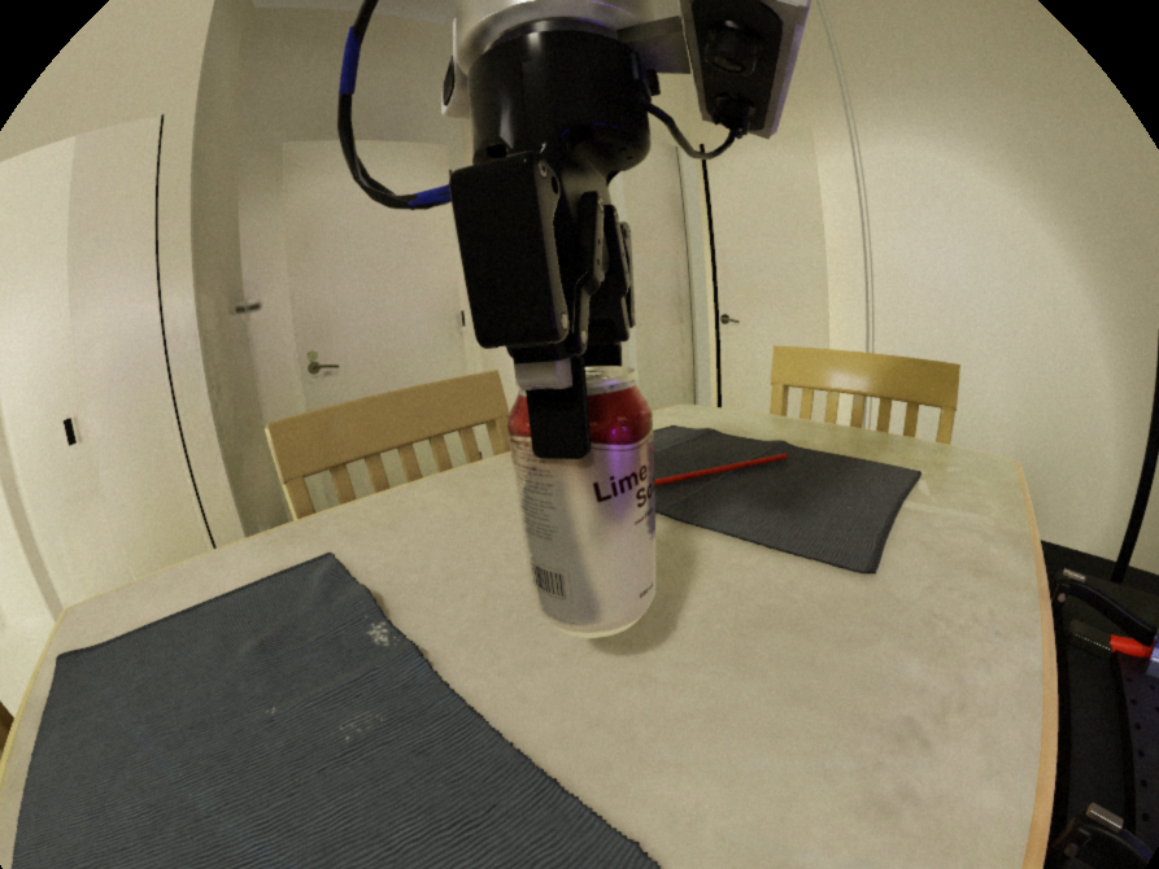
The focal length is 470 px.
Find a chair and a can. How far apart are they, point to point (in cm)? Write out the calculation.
Chair: at (923, 379), depth: about 71.4 cm
Can: at (613, 518), depth: about 18.9 cm
Difference across the image: about 70.3 cm
Depth difference = 71.4 - 18.9 = 52.5 cm
Straight-line distance = sqrt(difference across the image^2 + depth difference^2) = sqrt(70.3^2 + 52.5^2) = 87.7 cm
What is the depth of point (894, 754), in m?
0.170
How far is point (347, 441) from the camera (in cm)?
63.3
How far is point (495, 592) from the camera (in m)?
0.360
